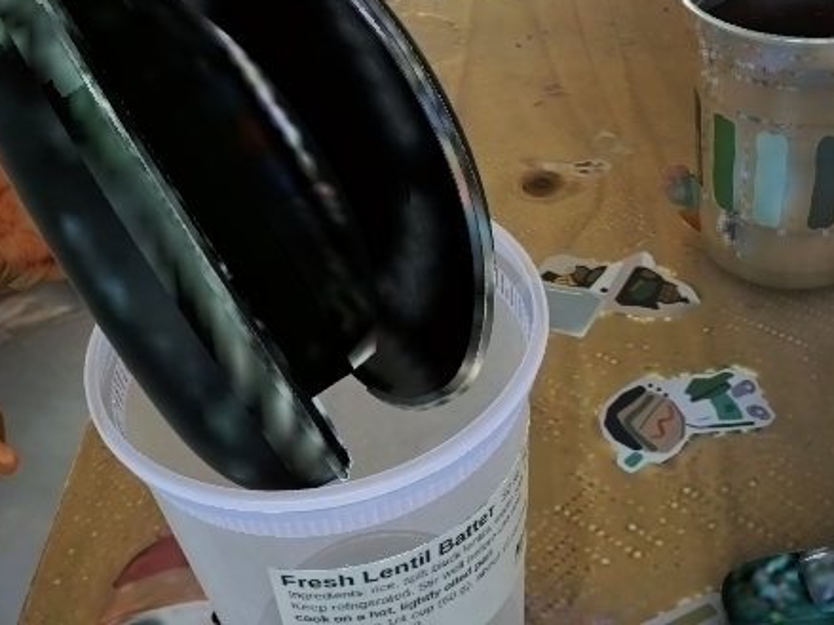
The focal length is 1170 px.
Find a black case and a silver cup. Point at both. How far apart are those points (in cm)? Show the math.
Black case: at (289, 139), depth ≈ 31.6 cm
Silver cup: at (796, 116), depth ≈ 41.5 cm
Offset across the image ≈ 17.5 cm
Depth offset = 41.5 − 31.6 = 9.9 cm
Straight-line distance = √(offset across the image² + depth offset²) = √(17.5² + 9.9²) = 20.1 cm
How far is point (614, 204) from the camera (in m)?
0.536
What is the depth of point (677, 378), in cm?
44.7
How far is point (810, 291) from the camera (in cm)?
47.2
